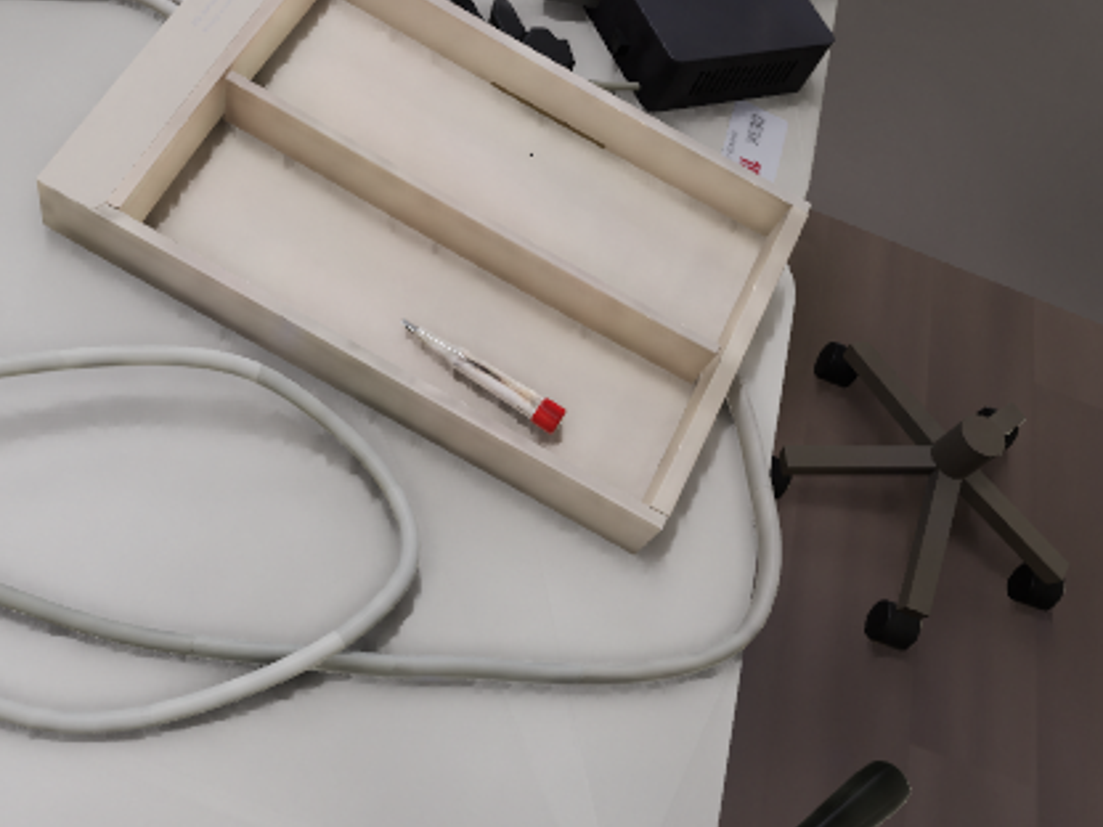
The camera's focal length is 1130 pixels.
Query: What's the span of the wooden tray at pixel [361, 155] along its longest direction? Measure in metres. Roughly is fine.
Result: Around 0.28 m, longest side.
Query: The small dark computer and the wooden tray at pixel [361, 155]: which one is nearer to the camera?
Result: It's the wooden tray.
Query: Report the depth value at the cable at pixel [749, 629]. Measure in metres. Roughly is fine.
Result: 0.45 m.
